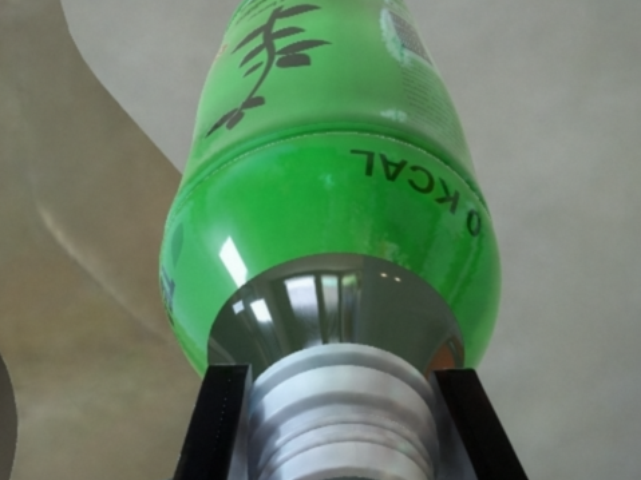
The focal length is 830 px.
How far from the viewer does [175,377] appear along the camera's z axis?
739 mm

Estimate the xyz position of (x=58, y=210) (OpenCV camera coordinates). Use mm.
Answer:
(-222, -25, 697)

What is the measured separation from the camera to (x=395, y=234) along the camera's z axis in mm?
135

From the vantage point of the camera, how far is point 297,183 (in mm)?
139

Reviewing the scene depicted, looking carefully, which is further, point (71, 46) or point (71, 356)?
point (71, 356)

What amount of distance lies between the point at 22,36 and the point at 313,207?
22.04 inches

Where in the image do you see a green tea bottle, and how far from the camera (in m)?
(340,137), 0.146 m

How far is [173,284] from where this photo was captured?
0.150 m

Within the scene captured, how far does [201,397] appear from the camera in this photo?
0.397ft

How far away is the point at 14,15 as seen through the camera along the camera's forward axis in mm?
619

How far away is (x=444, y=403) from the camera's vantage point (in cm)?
12.1

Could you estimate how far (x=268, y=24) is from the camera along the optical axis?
22.0cm

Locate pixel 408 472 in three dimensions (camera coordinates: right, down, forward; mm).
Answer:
(12, 31, 109)

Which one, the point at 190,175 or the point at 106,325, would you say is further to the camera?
the point at 106,325

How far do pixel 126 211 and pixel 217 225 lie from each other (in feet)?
1.887

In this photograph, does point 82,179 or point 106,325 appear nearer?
point 82,179

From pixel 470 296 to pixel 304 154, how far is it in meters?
0.038

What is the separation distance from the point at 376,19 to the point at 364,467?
14.0 cm
